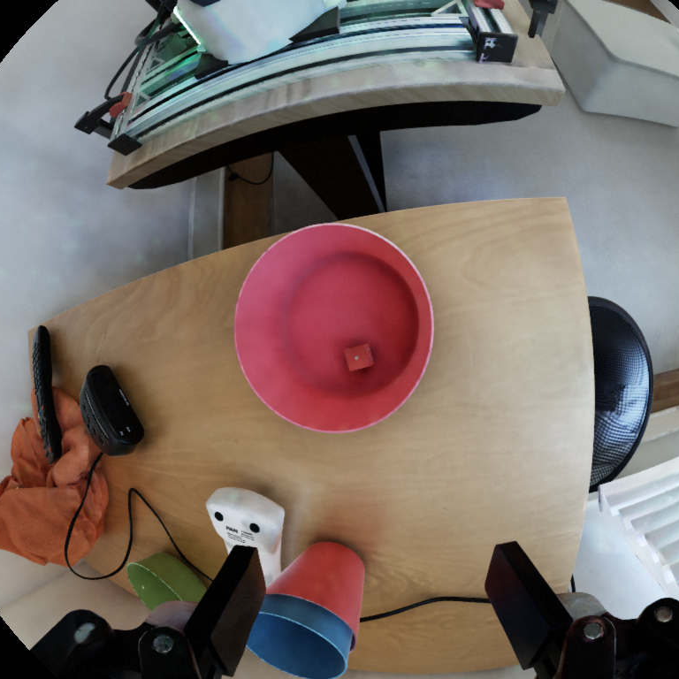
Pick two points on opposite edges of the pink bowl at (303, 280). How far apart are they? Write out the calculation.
Real size ≈ 12.1 cm
Opposite edges: (287, 420), (380, 235)
Size in pixels = √((380 - 287)² + (420 - 235)²) = 207 px
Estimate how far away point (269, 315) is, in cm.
21.0
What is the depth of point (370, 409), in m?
0.184
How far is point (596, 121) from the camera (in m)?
0.784
